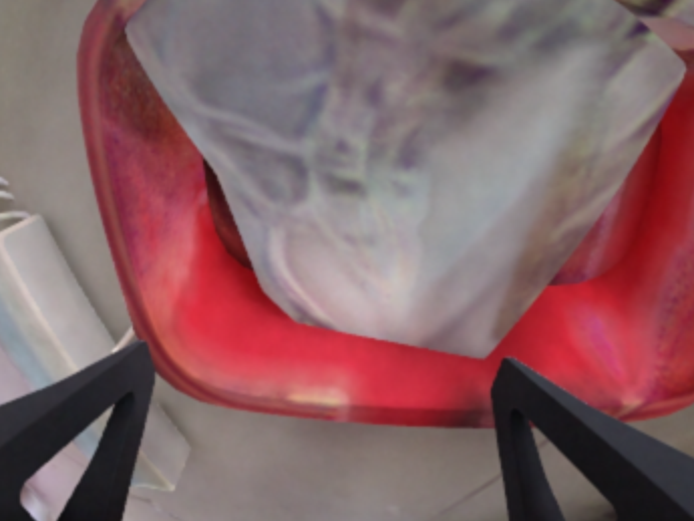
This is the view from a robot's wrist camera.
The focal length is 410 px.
**From the tips of the fingers, how far forward along the approach axis is the point at (x=433, y=131) in cm?**
0.9 centimeters.

**alignment move for the point at (x=176, y=192) in cm?**
5.2 centimeters left, 3.5 centimeters up.

**Is it the pale power strip seen at (x=13, y=302) or the point at (x=212, y=371) that's closer to the gripper fingers?**
The point at (x=212, y=371).

**Relative to where the hand is now, is the point at (x=433, y=131) left or right?**
Right.

